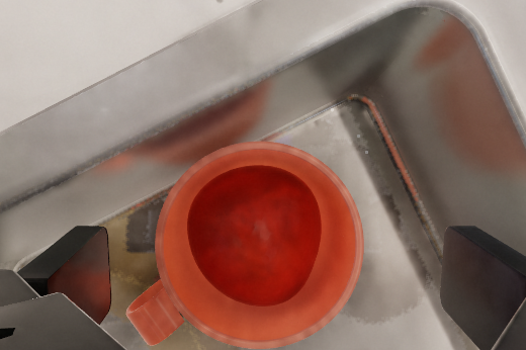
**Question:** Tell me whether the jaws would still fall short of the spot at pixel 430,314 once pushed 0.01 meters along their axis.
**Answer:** yes

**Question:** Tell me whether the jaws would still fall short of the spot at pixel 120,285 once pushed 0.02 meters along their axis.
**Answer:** yes

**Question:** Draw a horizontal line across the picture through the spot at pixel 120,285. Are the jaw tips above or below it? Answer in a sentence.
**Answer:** The jaw tips appear above the spot at pixel 120,285 in the picture.

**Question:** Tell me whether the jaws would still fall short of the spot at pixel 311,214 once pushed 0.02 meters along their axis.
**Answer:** no

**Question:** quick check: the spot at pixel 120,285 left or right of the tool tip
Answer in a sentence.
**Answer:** Aligning the TCP with the spot at pixel 120,285 requires a shift to the left.

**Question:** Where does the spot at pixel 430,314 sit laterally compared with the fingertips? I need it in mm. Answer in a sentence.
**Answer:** The side offset from the fingertips to the spot at pixel 430,314 works out to 58 millimeters to the right.

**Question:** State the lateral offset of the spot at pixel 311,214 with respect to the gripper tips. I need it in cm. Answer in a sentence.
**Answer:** The side-to-side move that centers the gripper on the spot at pixel 311,214 is 1.1 centimeters to the right.

